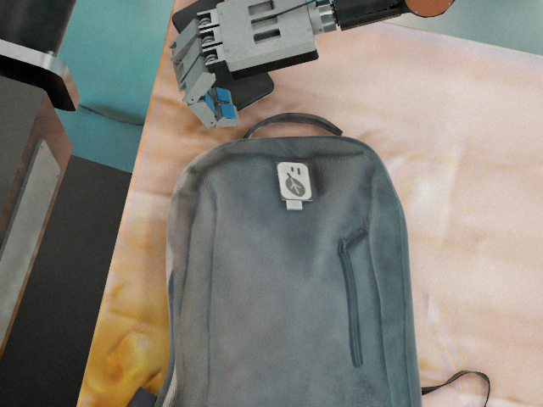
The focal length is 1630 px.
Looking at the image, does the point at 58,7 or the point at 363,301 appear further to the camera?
the point at 363,301

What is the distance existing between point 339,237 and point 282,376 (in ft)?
0.636

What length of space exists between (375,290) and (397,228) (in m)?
0.095

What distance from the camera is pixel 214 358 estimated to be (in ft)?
6.660

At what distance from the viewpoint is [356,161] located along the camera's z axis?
2124 millimetres

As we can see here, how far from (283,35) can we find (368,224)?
0.872 ft

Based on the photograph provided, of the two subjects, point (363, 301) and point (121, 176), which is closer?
point (363, 301)

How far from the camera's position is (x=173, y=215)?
6.964 feet

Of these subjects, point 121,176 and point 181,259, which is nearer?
point 181,259

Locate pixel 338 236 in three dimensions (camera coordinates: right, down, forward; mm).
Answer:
(84, 42, 2069)

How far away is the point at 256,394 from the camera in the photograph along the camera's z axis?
2.014 meters

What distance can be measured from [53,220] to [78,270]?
0.289 feet

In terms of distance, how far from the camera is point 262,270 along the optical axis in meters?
2.053

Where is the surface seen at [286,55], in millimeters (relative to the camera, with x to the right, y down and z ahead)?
(18, -184, 2033)

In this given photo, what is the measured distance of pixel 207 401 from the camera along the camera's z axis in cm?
202.1

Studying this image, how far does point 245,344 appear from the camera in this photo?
202.6cm

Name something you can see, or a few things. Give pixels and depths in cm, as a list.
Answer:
- grey backpack [327, 287]: 203.7 cm

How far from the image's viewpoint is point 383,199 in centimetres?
209.7
